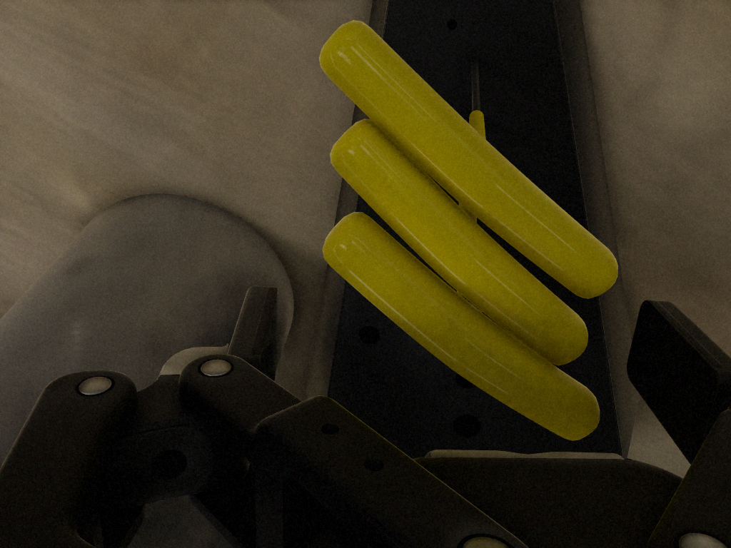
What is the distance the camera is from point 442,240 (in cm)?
13.3

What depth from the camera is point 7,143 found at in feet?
0.88

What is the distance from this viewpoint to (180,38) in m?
0.23

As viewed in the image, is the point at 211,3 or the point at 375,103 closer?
the point at 375,103

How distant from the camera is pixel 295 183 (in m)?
0.26

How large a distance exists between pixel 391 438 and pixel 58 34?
20.2cm

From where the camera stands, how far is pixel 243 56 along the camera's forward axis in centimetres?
23.6

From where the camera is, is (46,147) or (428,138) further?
(46,147)

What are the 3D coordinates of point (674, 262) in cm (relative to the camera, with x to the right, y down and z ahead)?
(12.3, -0.4, 26.3)

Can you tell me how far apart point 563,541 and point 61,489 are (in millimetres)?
63

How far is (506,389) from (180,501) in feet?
0.32

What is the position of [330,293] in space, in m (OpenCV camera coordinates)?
(-0.014, 0.008, 0.275)

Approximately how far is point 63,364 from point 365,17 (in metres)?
0.15

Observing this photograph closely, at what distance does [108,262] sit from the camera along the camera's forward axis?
0.750 ft

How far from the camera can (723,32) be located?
213 millimetres

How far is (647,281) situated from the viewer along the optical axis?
0.27 m

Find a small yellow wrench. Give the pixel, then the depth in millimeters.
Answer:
(410,284), 135 millimeters

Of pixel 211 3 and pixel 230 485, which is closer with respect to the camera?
pixel 230 485
